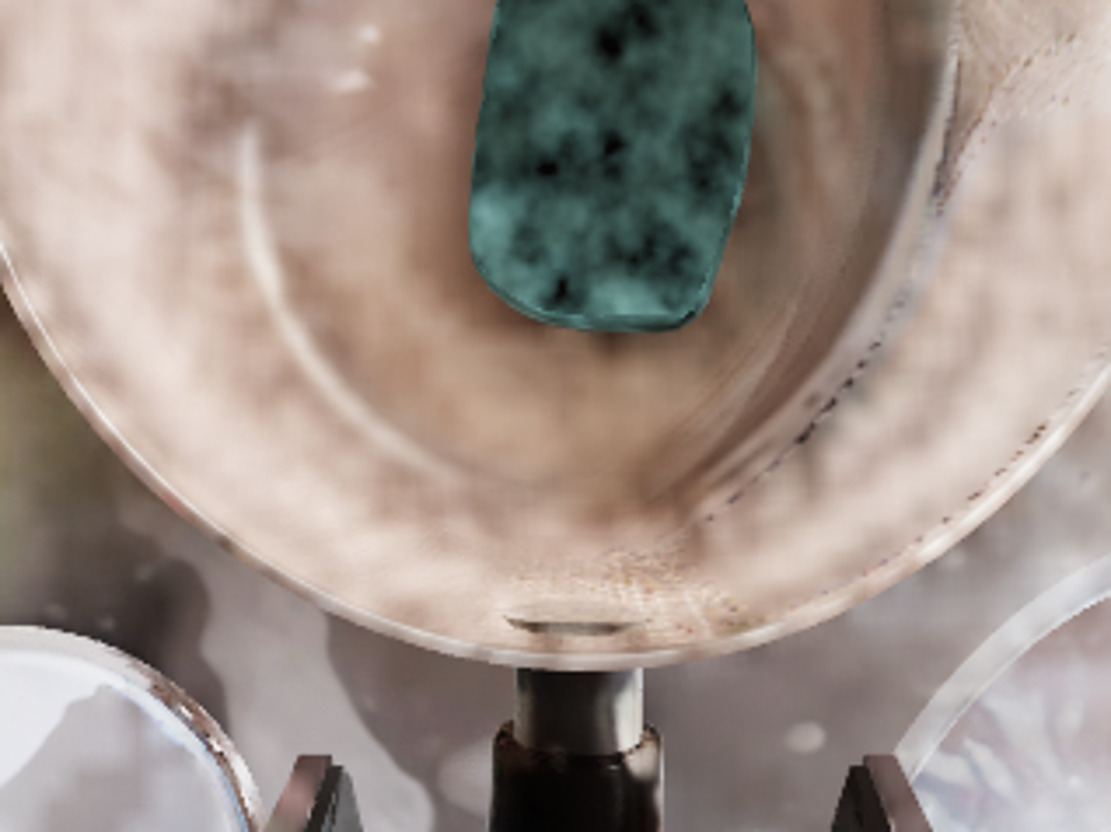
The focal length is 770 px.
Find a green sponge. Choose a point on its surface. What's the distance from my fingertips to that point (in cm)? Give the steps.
Where the fingertips would meet: pixel (597, 822), depth ≈ 10.7 cm
Green sponge: pixel (627, 204), depth ≈ 15.2 cm
Ahead = object depth − fingertip depth = 15.2 − 10.7 = 4.5 cm
Right of the fingertips ≈ 0.6 cm
Down from the fingertips ≈ -10.4 cm
Straight-line distance = √(ahead² + right² + down²) = √(4.5² + 0.6² + (-10.4)²) = 11.3 cm
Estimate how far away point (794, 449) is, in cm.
18.0
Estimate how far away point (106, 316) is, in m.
0.134
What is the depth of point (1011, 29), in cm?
15.2
